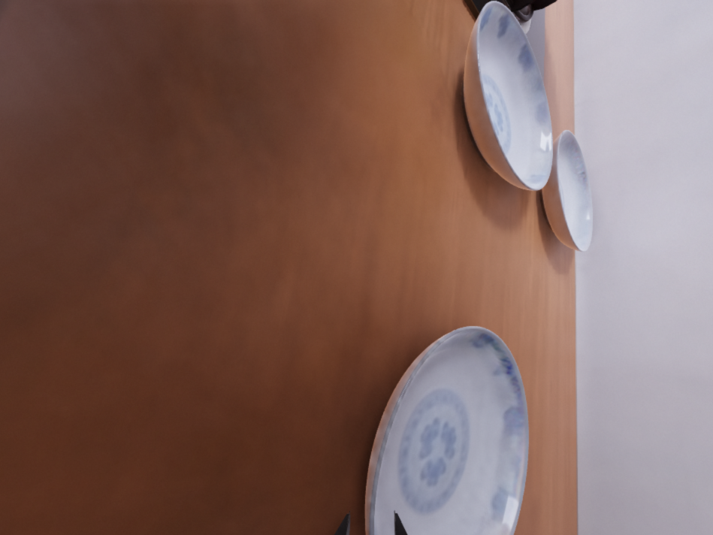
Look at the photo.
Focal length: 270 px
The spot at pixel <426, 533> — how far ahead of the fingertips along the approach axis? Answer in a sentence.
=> Ignoring sideways offset, the spot at pixel <426, 533> is ahead of the fingertips along the gripper's axis by 6.8 centimetres.
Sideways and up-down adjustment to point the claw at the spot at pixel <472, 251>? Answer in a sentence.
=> The in-plane displacement between the gripper axis and the spot at pixel <472, 251> amounts to 10.7 centimetres right and 17.5 centimetres up.
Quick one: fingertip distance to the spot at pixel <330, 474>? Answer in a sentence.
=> The spot at pixel <330, 474> is located 3.7 centimetres from the end effector's fingertips.
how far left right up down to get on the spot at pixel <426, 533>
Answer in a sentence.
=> In its own frame, the gripper should go toward the spot at pixel <426, 533> by 4.1 centimetres right and 6.2 centimetres down.
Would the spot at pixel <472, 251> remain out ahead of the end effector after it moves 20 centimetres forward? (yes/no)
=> no
